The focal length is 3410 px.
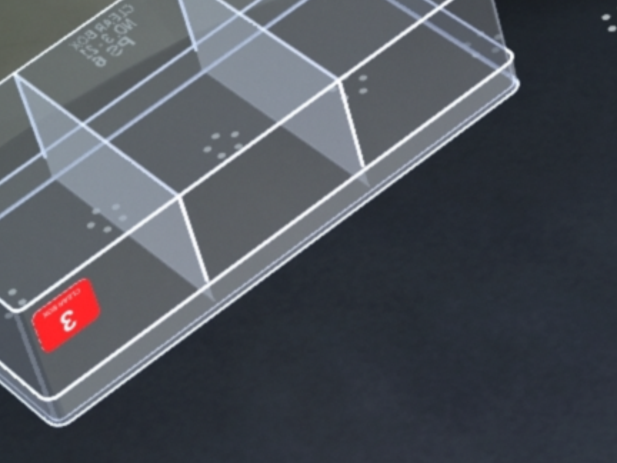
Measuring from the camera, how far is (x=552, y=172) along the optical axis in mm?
1259

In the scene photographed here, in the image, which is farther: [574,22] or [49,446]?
[574,22]

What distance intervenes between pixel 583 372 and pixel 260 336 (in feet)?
0.40

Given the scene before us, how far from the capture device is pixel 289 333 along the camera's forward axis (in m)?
1.23

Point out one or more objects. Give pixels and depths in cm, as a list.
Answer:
- clear plastic box (217,136): 112.8 cm

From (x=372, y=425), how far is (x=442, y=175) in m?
0.13

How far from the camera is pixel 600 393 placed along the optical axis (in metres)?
1.17

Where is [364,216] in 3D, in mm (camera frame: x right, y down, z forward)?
(21, -6, 1262)

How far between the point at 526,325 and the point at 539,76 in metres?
0.14

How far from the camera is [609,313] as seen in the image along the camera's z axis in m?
1.20

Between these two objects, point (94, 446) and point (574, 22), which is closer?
point (94, 446)

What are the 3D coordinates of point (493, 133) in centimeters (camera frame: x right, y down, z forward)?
(6.9, -3.7, 128.1)

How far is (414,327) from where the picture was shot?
1.21 metres

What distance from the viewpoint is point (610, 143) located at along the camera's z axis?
1.26 m

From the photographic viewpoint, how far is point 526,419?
1.17 m

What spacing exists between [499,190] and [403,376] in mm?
97

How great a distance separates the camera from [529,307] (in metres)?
1.21
